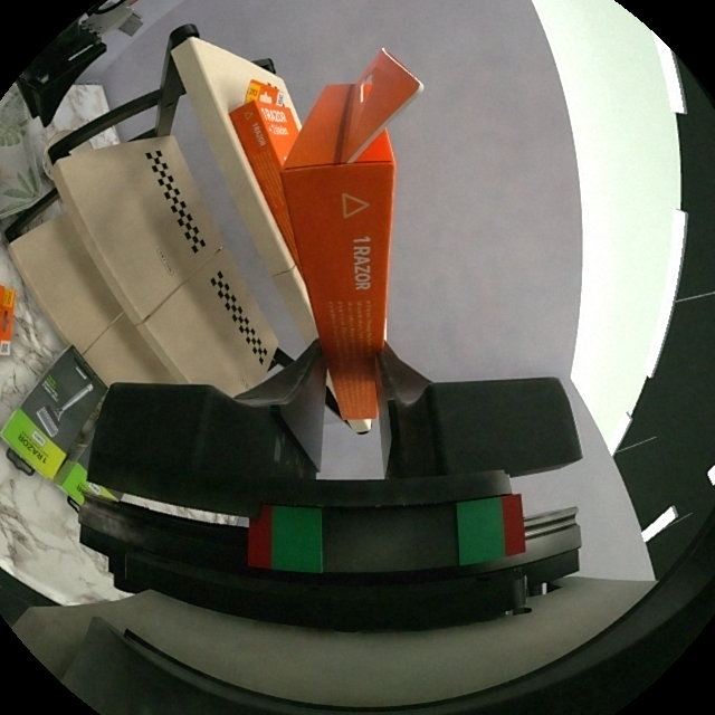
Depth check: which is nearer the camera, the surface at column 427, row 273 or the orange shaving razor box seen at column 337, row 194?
The orange shaving razor box seen at column 337, row 194.
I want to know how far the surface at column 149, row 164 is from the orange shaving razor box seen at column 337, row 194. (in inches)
18 in.
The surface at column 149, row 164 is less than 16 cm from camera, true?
No.
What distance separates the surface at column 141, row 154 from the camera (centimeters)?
28 cm.
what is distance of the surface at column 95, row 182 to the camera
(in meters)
0.22 m.
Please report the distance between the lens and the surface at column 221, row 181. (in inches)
20 in.
